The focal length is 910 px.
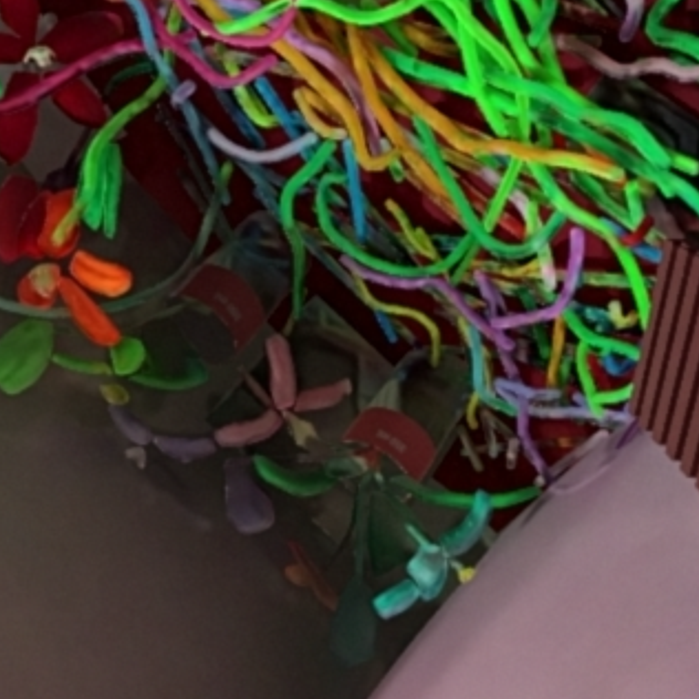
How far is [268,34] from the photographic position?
0.463m

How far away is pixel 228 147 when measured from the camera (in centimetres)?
53.1

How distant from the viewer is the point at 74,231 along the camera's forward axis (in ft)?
1.692

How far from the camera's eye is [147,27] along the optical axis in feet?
1.613

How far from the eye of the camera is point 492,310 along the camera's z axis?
21.87 inches

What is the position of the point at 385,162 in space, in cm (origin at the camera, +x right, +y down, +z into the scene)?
(1.6, -9.2, 48.8)

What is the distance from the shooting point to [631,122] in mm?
412

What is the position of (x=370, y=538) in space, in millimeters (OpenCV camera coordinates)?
(12, 127, 592)

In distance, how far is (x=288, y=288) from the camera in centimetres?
63.1

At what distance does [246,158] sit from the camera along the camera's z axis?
20.96 inches

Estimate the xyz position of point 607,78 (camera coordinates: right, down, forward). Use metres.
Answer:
(0.118, -0.123, 0.462)

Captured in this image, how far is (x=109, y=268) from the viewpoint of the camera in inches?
19.99
